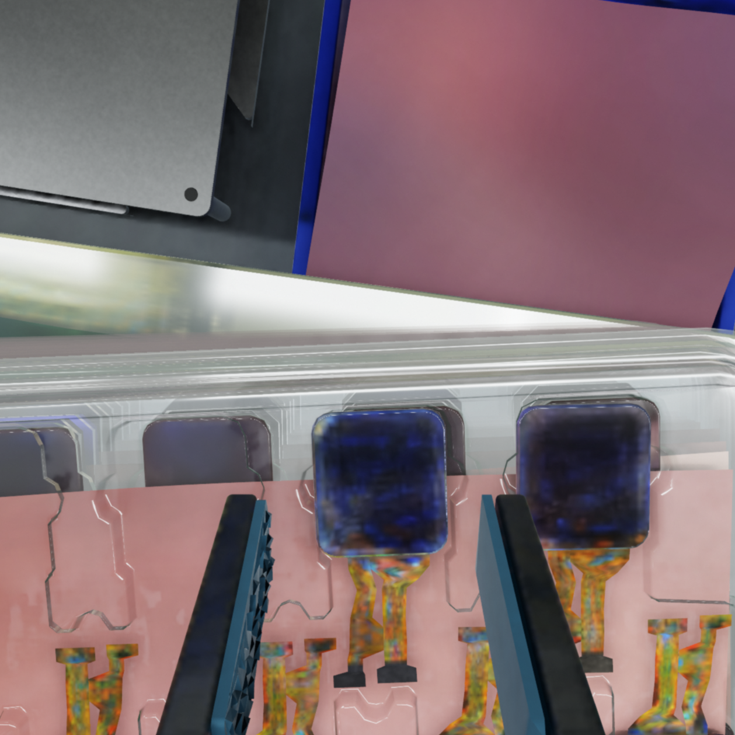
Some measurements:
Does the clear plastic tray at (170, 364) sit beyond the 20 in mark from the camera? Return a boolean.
false
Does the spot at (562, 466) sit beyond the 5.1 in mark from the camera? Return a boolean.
true
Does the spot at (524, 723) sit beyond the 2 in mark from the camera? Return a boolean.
true
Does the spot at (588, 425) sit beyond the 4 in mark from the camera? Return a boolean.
true
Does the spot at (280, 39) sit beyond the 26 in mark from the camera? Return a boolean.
true
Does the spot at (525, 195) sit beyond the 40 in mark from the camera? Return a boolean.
false
